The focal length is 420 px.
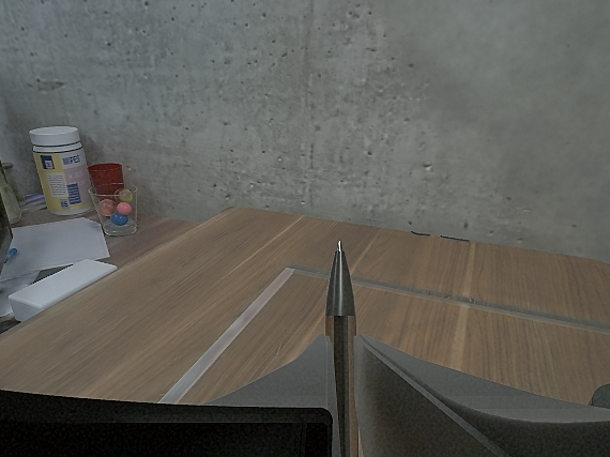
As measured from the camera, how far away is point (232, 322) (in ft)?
1.739

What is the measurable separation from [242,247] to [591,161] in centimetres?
59.0

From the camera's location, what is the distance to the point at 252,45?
818 mm

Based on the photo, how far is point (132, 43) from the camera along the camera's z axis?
36.45 inches

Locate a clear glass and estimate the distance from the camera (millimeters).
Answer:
(104, 200), 898 millimeters

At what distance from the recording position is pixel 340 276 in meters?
0.108

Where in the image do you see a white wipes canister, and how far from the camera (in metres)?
[63, 143], 1.003 metres

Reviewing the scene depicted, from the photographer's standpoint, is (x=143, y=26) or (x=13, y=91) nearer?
(x=143, y=26)

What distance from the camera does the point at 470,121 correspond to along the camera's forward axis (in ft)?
2.327

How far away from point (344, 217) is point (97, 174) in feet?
1.894

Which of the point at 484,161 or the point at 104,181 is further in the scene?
the point at 104,181

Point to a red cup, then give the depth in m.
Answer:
(115, 170), 0.982 m

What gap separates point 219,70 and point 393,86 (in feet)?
1.183

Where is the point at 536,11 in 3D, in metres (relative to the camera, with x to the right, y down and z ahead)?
(0.345, -0.323, 0.623)

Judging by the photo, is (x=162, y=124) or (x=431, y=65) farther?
(x=162, y=124)

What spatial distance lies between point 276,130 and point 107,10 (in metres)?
0.465

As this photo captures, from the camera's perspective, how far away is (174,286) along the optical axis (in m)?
0.615

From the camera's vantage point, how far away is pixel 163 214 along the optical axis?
1067 mm

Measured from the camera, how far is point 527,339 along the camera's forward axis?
1.636 feet

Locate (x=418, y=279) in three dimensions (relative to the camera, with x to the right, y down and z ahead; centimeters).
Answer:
(17.5, 7.9, 63.5)
